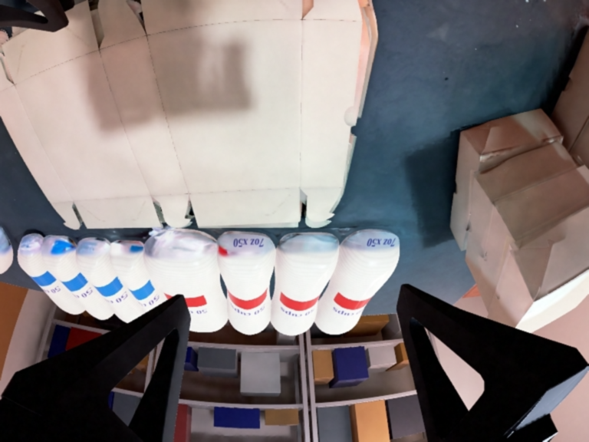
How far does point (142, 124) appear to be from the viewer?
256mm

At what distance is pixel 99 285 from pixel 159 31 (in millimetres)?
405

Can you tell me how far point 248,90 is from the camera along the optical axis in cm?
24.3

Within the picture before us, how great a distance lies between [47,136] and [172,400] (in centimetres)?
34.3

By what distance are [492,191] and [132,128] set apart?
1.258 ft

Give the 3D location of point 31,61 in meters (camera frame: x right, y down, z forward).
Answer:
(-0.273, -0.166, 0.175)

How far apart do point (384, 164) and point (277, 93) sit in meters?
0.16

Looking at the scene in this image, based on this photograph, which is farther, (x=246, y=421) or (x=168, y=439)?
(x=246, y=421)

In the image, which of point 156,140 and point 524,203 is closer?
point 524,203

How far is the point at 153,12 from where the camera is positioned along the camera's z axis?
0.17 m

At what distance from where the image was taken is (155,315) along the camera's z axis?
3.32 inches

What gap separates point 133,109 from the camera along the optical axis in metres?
0.24

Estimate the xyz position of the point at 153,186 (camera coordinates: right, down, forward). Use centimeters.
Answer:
(-17.2, -4.2, 32.0)

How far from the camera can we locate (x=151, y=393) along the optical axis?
0.08m

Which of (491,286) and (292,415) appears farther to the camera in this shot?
(292,415)

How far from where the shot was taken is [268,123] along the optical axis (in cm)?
27.1

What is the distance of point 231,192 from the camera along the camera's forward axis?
0.34m
